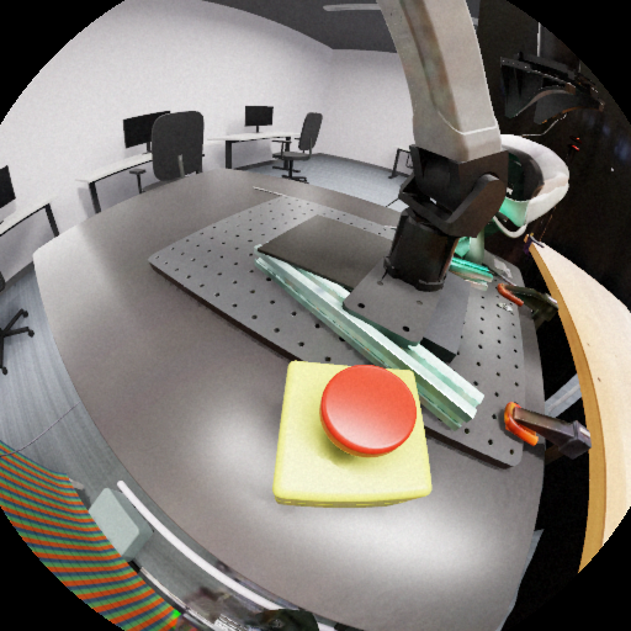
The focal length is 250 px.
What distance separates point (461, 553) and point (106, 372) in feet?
1.036

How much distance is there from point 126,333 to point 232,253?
156mm

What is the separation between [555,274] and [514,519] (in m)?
0.591

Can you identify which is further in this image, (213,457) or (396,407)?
(213,457)

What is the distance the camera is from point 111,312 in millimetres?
219

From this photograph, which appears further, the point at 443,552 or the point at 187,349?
the point at 187,349

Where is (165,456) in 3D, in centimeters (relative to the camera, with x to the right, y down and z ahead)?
(-10.3, 9.7, 13.5)

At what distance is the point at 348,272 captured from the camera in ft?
0.764

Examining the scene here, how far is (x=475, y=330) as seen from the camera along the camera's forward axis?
0.785 feet

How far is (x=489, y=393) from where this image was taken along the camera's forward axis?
0.598ft

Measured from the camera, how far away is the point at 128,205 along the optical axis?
0.455m

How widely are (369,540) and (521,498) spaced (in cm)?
13.7

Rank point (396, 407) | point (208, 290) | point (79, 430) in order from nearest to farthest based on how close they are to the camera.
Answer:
point (396, 407), point (208, 290), point (79, 430)

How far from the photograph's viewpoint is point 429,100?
0.121 m

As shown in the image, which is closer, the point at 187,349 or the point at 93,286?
the point at 187,349

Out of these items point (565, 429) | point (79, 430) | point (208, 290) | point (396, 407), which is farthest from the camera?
point (79, 430)

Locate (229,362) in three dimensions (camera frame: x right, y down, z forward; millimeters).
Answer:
(-71, 39, 199)

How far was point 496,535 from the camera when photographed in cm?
10.2

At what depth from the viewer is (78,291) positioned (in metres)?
0.235

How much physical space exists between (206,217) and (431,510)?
49.3 cm

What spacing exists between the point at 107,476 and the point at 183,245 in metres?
1.087

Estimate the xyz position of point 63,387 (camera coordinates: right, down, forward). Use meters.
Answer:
(-1.381, 0.395, 0.859)

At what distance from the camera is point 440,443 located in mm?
162
